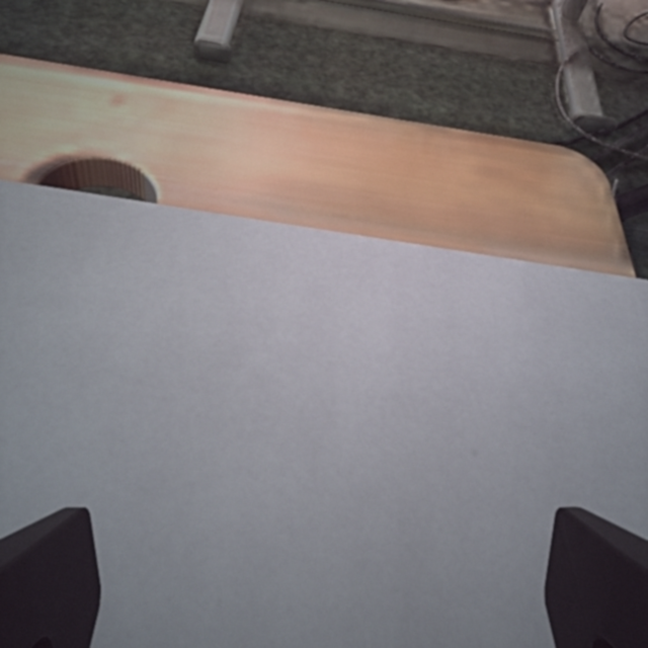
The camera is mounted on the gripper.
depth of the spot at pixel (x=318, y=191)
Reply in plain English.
It's roughly 0.319 m from the lens.
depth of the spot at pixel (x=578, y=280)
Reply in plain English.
It's roughly 0.288 m from the lens.
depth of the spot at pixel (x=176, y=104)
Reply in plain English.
It's roughly 0.338 m from the lens.
